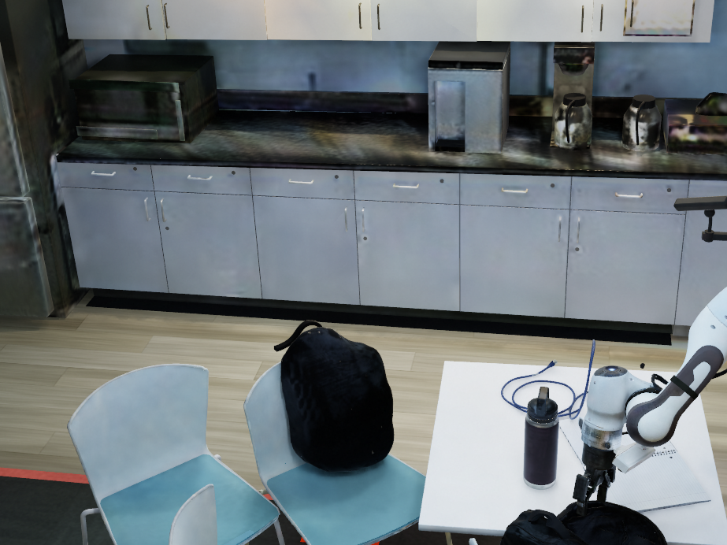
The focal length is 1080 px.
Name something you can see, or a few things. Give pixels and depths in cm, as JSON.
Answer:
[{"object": "chair", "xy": [192, 532], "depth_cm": 276.8}, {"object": "blue cable", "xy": [593, 348], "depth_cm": 303.6}, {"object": "black backpack", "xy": [322, 400], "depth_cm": 326.1}, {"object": "dark water bottle", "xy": [538, 447], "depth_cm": 275.9}]

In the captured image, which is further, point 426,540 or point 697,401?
point 426,540

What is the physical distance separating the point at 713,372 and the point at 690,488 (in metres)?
0.622

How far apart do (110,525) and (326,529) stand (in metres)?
0.639

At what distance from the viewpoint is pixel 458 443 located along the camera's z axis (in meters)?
3.014

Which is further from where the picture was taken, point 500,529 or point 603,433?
point 500,529

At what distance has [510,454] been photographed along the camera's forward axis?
2961mm

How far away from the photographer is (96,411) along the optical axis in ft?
10.579

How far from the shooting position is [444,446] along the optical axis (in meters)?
3.003

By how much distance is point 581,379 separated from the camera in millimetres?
3269

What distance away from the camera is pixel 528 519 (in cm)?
248.0

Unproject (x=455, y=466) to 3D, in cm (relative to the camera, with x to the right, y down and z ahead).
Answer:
(24.8, 52.3, 292.5)

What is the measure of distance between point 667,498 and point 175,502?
1444mm

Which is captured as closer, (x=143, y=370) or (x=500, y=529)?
(x=500, y=529)

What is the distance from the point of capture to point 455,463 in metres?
2.937

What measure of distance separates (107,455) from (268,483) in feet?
1.621

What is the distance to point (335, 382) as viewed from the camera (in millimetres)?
3247

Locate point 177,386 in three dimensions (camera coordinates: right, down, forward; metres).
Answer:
(-0.576, 0.353, 3.363)
